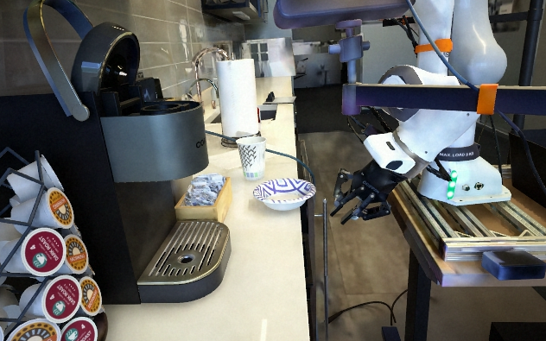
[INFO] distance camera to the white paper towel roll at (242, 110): 1340 millimeters.
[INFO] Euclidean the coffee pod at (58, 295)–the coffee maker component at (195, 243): 260 millimeters.
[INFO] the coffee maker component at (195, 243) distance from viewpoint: 637 millimeters.
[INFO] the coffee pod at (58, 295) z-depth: 398 millimeters.
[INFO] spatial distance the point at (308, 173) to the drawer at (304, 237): 319 millimeters.
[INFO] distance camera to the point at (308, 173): 1206 millimeters.
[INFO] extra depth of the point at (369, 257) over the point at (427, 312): 1071 millimeters.
